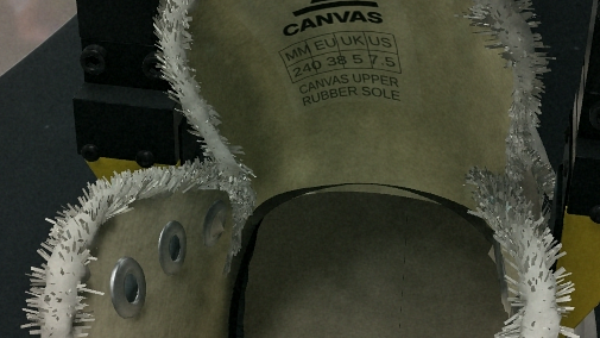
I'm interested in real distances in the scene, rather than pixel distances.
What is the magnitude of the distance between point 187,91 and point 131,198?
2.7 centimetres

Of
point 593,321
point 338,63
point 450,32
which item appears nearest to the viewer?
point 450,32

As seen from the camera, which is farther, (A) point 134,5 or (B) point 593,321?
(B) point 593,321

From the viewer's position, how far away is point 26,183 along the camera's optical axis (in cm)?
41.6

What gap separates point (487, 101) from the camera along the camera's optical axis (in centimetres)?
23.0

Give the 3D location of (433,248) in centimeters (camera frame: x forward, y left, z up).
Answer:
(33.4, -3.5, -2.1)

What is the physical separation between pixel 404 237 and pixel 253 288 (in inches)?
1.71

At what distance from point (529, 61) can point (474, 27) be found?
0.015m

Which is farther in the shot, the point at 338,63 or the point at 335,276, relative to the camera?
the point at 335,276

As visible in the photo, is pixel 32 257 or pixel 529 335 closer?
pixel 529 335

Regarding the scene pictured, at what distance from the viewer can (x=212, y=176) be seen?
244 mm

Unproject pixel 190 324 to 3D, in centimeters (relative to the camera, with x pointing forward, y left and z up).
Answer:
(25.3, 2.2, -3.1)

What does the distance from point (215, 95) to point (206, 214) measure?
0.034m

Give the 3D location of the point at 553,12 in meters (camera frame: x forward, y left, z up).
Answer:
(0.491, -0.099, 0.061)

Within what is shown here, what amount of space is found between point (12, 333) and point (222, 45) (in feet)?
0.551

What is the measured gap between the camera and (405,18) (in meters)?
0.229

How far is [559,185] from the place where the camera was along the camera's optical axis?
9.66 inches

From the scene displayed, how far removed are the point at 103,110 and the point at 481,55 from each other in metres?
0.072

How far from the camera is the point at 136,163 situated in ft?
0.799

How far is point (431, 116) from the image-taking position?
252mm

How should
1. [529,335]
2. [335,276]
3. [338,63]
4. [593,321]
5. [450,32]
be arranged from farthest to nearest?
[335,276]
[593,321]
[338,63]
[450,32]
[529,335]

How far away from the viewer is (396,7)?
0.743 ft

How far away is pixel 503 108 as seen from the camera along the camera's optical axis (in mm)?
221
